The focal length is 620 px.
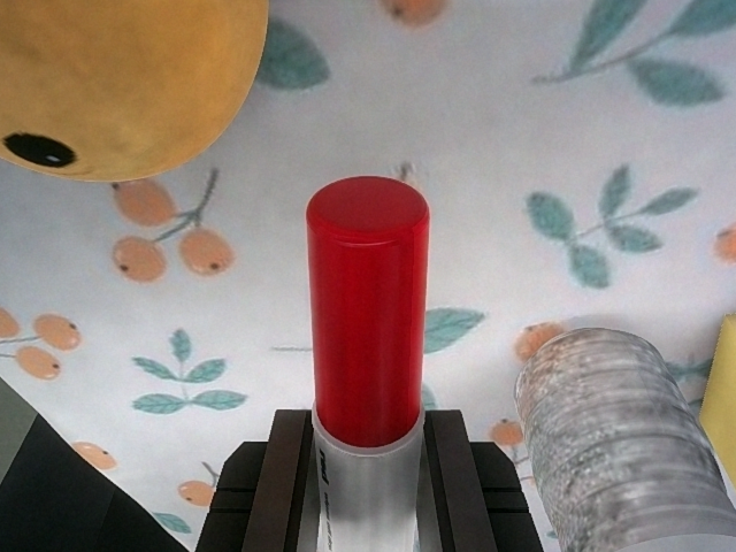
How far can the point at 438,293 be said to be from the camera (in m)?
0.257

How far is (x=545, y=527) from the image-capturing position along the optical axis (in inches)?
14.47

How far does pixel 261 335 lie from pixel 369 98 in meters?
0.117

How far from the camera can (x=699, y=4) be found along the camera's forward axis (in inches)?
7.32

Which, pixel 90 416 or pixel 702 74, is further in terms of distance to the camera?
pixel 90 416

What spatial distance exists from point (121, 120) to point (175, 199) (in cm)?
11.2

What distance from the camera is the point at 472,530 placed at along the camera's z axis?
0.254 feet

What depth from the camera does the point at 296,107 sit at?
0.207 m

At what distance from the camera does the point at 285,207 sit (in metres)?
0.231

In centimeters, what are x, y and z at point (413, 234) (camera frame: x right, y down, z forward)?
(0.5, -0.5, 7.1)

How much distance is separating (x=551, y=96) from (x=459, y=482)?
0.155 metres

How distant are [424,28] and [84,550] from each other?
485 mm

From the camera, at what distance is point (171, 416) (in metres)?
0.306

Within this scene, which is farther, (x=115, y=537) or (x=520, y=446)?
(x=115, y=537)

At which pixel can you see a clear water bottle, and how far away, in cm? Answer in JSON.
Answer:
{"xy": [620, 493], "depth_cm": 20.2}

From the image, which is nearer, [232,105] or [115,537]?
[232,105]

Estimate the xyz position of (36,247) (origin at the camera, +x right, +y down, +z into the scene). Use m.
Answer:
(-0.128, -0.011, 0.240)

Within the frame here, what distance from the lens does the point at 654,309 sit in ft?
0.859
